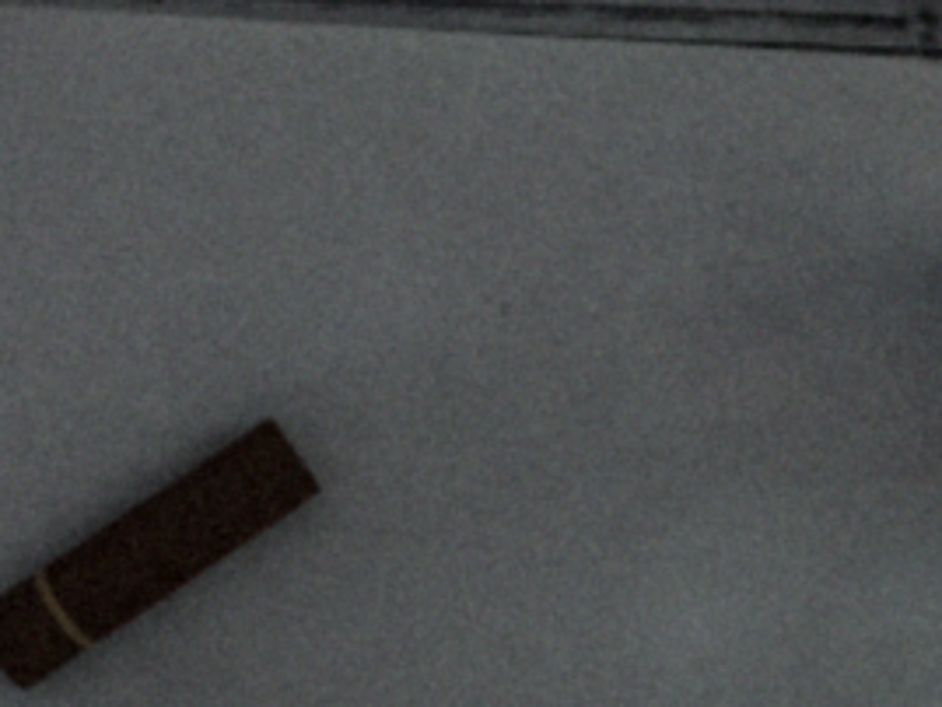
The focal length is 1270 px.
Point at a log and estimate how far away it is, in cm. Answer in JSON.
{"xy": [89, 614], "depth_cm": 59.1}
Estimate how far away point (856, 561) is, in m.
0.664
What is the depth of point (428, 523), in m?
0.651
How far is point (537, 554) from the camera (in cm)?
65.3
